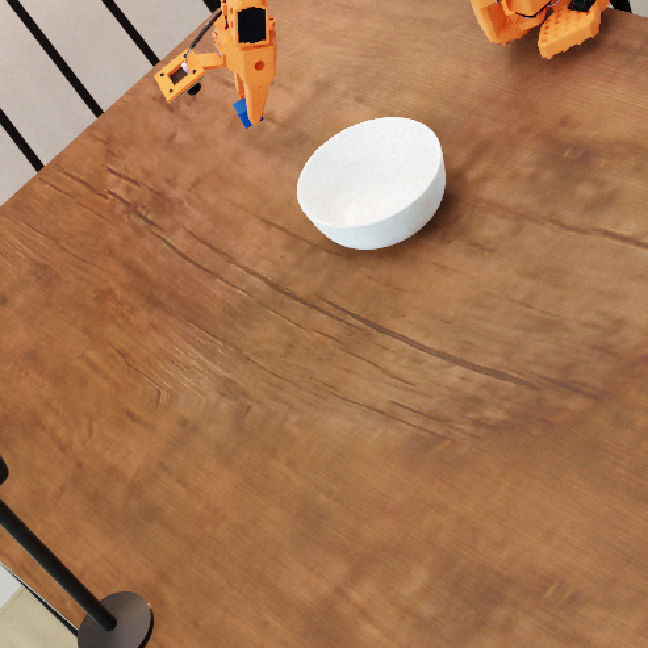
* **the white bowl located at (x=398, y=159) physical width:** 0.4 feet
